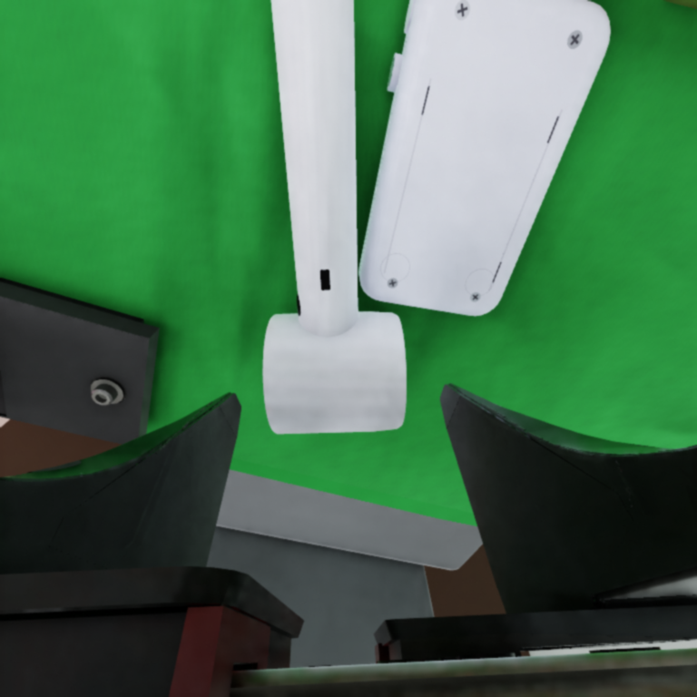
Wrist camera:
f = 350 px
Camera-to-point [480, 31] range? Use inches.
4
Check which of point [163, 501] and point [333, 204] is farther from the camera.
point [333, 204]
Say the depth of point [144, 516]. Use inches.
3
